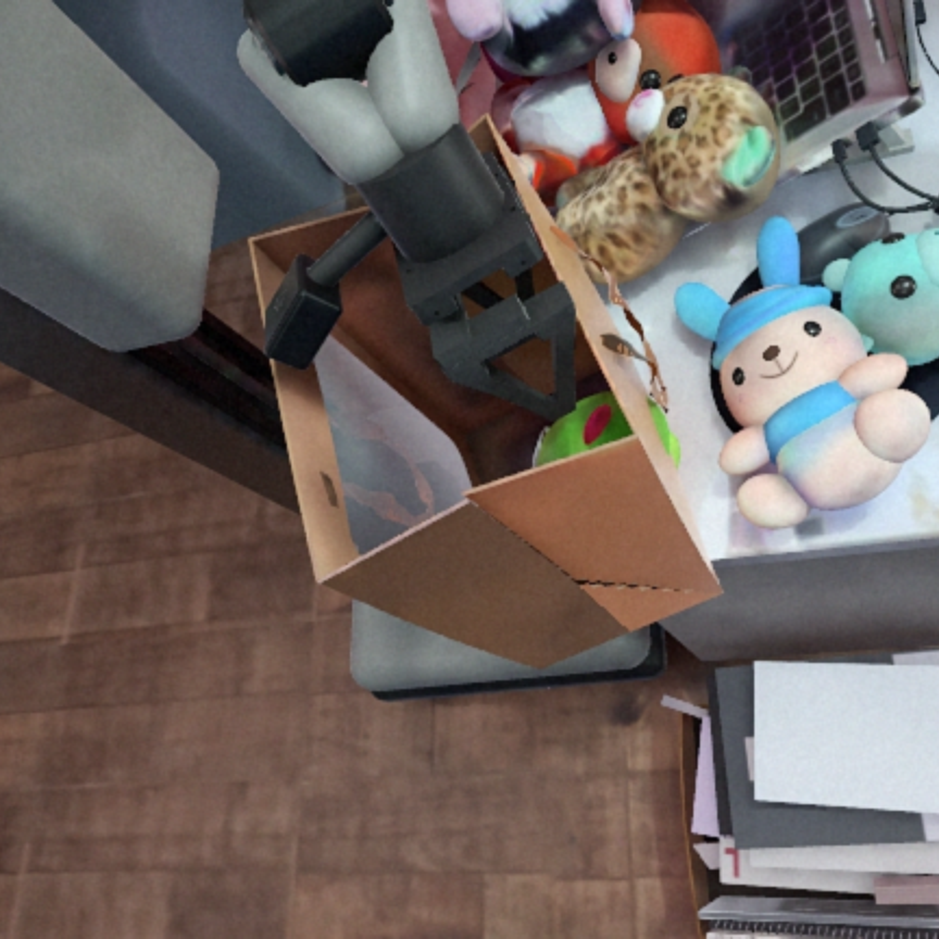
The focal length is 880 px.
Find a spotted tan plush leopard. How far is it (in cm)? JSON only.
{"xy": [694, 170], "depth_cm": 63.2}
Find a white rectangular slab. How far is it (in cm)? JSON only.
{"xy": [800, 757], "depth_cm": 102.9}
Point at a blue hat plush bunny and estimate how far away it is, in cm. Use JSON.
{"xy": [792, 353], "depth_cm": 58.9}
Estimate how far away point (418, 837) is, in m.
1.427
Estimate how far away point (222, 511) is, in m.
1.773
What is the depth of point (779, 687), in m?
1.062
